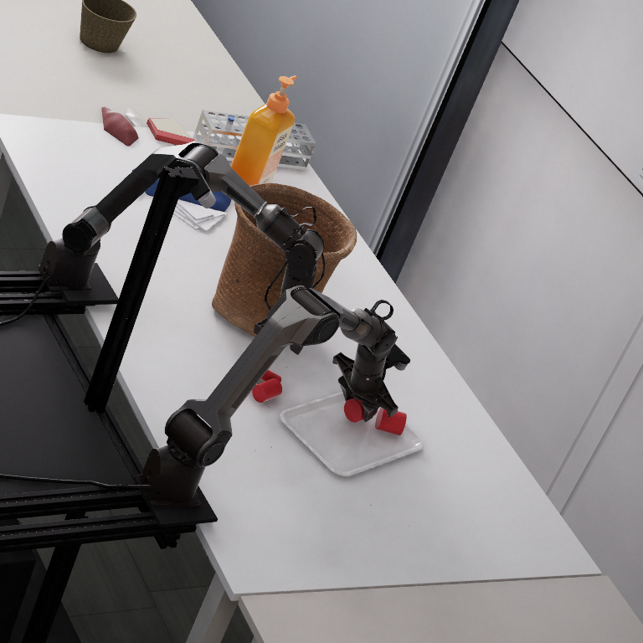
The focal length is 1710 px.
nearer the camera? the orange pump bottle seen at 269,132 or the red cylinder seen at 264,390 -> the red cylinder
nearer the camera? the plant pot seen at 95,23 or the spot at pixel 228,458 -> the spot at pixel 228,458
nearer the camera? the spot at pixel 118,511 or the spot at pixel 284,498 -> the spot at pixel 284,498
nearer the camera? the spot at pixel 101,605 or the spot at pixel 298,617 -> the spot at pixel 298,617
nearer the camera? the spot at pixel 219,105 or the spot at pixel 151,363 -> the spot at pixel 151,363
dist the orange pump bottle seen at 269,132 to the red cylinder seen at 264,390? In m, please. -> approx. 0.76 m
